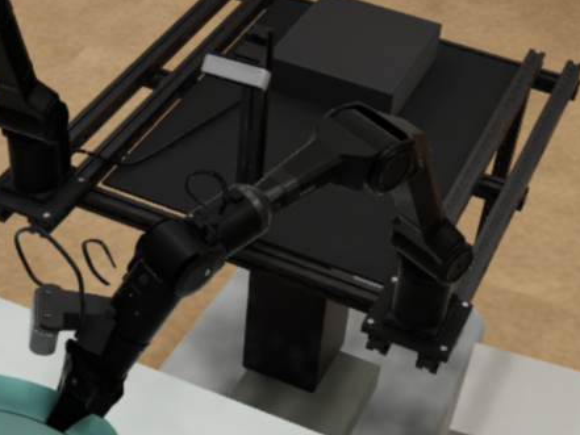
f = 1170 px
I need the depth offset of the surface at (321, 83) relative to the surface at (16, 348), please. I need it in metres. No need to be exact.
0.3 m
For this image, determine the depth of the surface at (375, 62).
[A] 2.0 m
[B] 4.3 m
A
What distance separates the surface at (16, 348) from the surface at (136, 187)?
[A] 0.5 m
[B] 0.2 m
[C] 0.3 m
C
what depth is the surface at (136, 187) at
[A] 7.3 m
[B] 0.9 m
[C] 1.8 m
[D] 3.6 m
C
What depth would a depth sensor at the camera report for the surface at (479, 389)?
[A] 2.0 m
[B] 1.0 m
A
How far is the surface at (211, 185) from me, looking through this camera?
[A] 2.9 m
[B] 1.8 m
B
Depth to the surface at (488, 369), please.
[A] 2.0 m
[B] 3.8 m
A
